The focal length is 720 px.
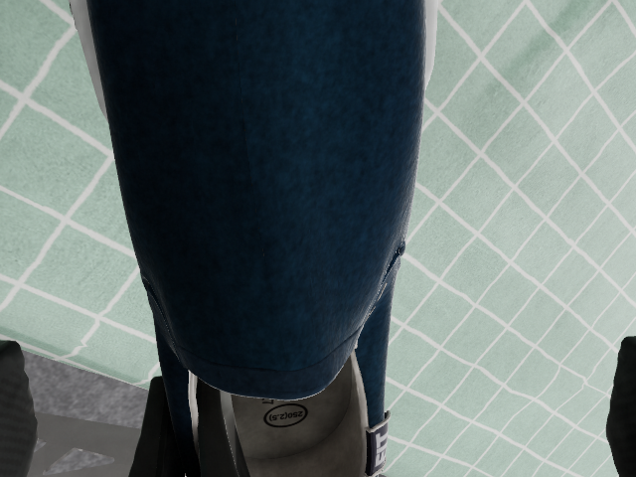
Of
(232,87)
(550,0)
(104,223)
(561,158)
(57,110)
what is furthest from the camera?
(561,158)

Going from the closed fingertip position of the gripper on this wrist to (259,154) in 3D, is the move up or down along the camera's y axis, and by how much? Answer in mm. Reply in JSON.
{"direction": "up", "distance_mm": 42}

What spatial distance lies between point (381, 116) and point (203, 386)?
9.8 cm

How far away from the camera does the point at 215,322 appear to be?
0.529 ft

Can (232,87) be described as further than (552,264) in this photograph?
No

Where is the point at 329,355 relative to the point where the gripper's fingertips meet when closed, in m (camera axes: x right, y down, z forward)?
(0.002, 0.003, 0.046)

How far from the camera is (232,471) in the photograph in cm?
20.3

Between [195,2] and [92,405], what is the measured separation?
4.419 ft

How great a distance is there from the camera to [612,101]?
1.566ft

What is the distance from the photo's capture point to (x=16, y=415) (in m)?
0.117

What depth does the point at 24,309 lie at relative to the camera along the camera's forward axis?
0.353 meters

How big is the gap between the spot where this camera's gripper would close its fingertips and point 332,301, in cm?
4.9

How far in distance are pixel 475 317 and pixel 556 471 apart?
10.52 inches

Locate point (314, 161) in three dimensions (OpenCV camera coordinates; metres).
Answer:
(-0.001, -0.017, 0.163)

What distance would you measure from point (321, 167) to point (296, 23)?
0.032 meters

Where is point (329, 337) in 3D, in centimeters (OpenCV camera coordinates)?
(0.3, 2.3, 17.0)

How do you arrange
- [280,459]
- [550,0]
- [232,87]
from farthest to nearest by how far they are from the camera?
[550,0]
[280,459]
[232,87]

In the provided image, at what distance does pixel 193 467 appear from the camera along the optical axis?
21.8 cm

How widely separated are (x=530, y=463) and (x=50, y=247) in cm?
49.5

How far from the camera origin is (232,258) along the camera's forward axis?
0.157 m

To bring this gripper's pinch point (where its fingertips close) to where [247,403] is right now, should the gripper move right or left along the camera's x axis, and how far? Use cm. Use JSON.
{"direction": "left", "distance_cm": 2.7}

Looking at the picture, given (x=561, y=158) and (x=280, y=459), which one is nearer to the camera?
(x=280, y=459)

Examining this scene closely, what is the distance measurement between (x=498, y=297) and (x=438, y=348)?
2.23 inches

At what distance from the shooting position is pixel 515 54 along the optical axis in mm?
421

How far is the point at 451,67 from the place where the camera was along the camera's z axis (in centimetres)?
40.4

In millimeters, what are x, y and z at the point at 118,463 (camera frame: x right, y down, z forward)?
(-139, 157, 505)

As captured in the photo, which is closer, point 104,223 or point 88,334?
point 104,223
